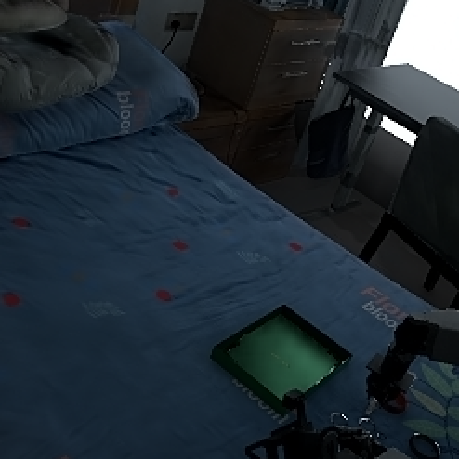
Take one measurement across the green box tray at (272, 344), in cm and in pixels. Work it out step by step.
Real span ≈ 23.6 cm
Opposite edges: (246, 327), (319, 388)
Apparent span = √((319 - 246)² + (388 - 327)²) = 95 px
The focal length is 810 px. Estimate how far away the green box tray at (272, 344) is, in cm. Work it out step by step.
Distance from the camera = focal length · real span / apparent span = 810 · 23.6 / 95 = 201.2 cm
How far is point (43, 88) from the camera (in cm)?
244.4
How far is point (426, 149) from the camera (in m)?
2.88
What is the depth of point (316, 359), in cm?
200.9
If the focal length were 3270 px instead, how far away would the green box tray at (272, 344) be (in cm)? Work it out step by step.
Distance from the camera = focal length · real span / apparent span = 3270 · 23.6 / 95 = 812.3 cm
